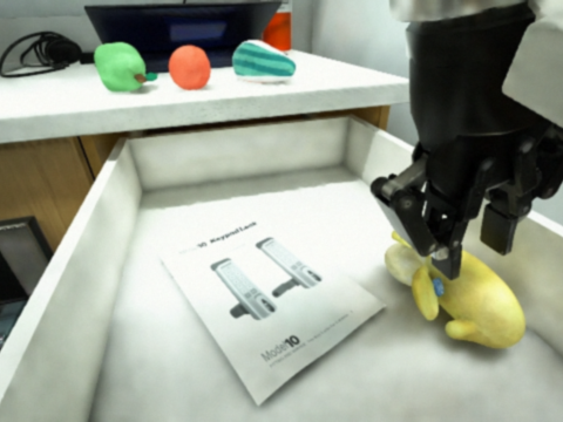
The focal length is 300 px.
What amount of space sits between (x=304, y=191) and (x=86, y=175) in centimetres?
31.6

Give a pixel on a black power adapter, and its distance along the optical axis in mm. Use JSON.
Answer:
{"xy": [56, 50], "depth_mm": 676}

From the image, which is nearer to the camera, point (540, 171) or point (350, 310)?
point (540, 171)

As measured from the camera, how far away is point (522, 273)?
10.98 inches

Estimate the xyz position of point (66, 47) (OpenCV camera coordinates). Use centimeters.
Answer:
(-49.8, -37.7, 68.0)

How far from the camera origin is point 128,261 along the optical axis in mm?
356

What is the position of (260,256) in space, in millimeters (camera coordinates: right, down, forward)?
(-25, 54, 359)

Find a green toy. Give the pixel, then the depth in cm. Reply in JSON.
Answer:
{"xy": [120, 61], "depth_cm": 38.2}

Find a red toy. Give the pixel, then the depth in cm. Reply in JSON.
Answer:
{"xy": [184, 70], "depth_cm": 38.4}

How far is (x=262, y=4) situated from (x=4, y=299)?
25.89 inches

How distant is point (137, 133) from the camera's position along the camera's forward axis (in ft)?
2.261

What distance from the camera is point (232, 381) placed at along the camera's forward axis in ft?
0.781

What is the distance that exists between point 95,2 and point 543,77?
100.8 centimetres

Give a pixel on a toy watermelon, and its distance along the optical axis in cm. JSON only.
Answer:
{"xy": [255, 63], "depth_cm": 42.0}

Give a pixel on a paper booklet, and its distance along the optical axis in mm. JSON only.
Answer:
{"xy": [259, 284], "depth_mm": 322}

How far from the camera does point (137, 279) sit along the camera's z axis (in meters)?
0.331

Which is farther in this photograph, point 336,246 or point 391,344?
point 336,246

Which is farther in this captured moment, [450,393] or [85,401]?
[450,393]

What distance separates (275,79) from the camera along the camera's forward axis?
425 mm

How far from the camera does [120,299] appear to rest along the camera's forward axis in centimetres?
30.7

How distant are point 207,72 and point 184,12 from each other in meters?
0.249

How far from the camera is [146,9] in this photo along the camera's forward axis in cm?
51.9
